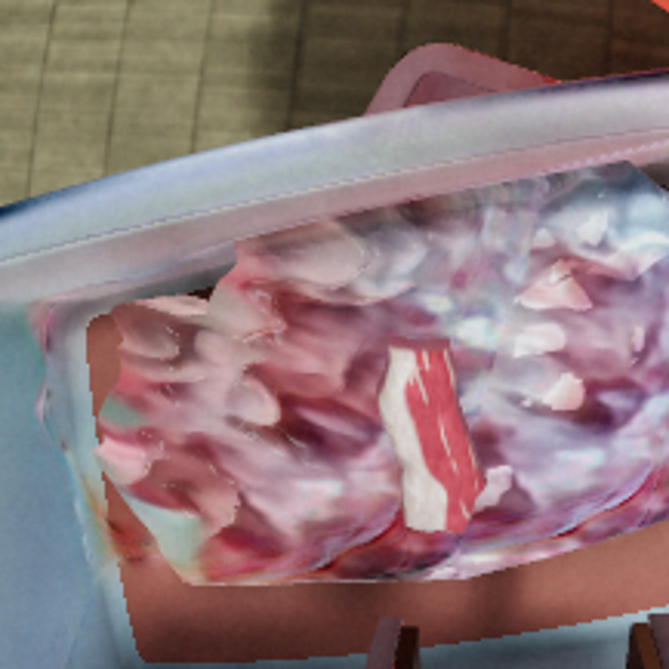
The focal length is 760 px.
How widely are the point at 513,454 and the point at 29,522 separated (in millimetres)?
152

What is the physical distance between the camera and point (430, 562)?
22.3 cm

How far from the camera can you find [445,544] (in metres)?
0.220

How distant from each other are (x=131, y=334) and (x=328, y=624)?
118mm

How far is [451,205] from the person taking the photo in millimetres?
176

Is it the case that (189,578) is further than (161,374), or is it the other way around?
(189,578)

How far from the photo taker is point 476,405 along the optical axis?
0.203 metres

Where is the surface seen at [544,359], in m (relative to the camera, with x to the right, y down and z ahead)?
(0.055, 0.007, 0.193)

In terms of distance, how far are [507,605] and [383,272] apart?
0.124 meters

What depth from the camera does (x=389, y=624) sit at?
12.3 centimetres

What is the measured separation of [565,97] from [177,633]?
0.228m

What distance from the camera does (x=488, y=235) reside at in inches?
7.04

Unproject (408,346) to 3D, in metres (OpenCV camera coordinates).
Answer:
(0.018, 0.003, 0.185)

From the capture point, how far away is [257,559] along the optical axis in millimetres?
228

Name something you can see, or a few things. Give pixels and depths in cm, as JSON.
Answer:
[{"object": "meat slice", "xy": [414, 399], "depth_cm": 18.7}]

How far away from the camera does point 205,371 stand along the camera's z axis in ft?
0.684
